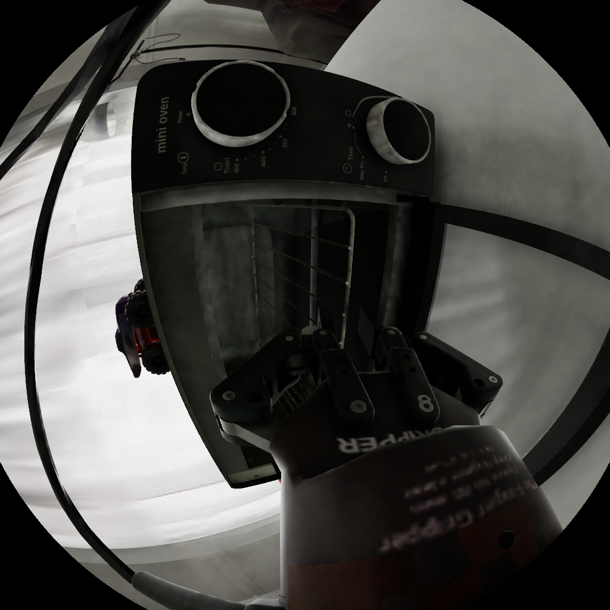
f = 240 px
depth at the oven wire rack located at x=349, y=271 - 15 cm
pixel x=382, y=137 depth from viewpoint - 10 cm
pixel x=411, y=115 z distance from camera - 9 cm
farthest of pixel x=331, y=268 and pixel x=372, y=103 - Pixel x=331, y=268
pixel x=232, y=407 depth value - 8 cm
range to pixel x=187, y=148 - 8 cm
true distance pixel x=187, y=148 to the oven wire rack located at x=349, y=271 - 12 cm
